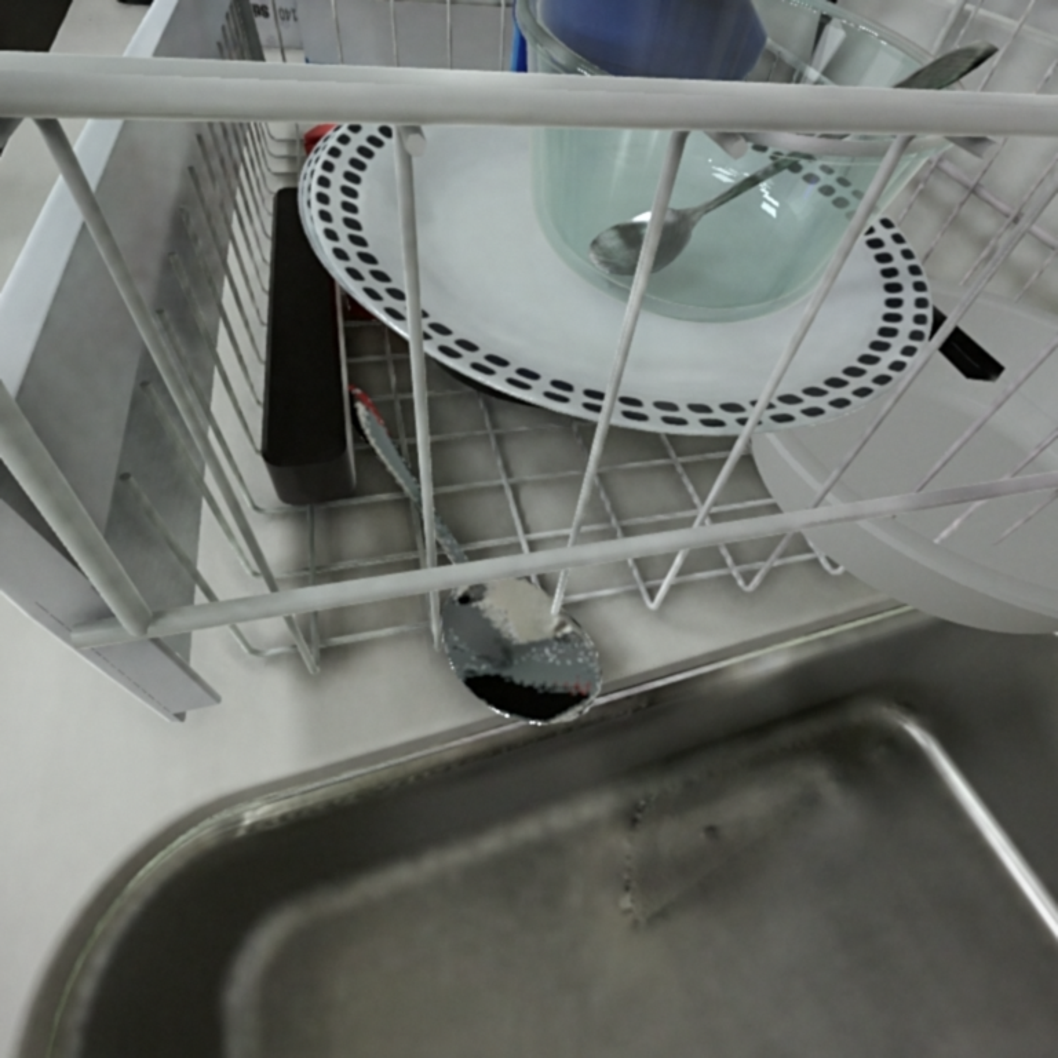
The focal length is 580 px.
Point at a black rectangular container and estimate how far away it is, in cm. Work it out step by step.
Pixel: (303, 331)
Edge pixels: (266, 348), (344, 342)
Size in pixels = √((344 − 266)² + (348 − 342)²) = 78 px
Real size ≈ 3.8 cm
Distance from the camera = focal length × real size ÷ size in pixels = 580 × 3.8 ÷ 78 = 28.3 cm
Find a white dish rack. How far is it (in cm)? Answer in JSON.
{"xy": [98, 431], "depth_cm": 12.7}
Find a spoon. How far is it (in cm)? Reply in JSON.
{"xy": [513, 627], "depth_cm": 21.7}
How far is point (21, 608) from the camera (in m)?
0.113
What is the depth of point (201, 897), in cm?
21.5
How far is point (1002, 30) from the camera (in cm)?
34.0
